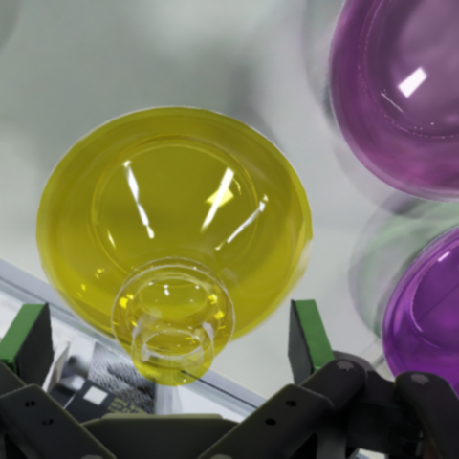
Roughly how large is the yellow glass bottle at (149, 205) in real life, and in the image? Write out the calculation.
True span ≈ 13.6 cm
Endpoints: (81, 136), (266, 322)
Span in pixels = √((266 − 81)² + (322 − 136)²) = 262 px
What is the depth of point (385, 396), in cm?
14.5
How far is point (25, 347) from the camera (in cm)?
16.2
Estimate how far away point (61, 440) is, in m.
0.11
